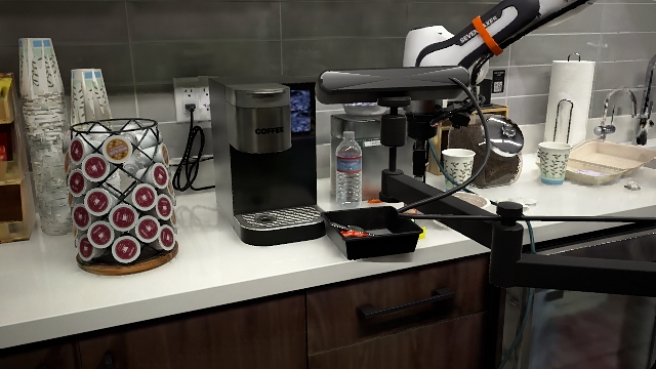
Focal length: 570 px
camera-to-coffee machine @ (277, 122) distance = 113.7 cm
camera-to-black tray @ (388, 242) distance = 113.2 cm
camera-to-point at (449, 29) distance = 179.6 cm
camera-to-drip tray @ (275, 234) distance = 119.8 cm
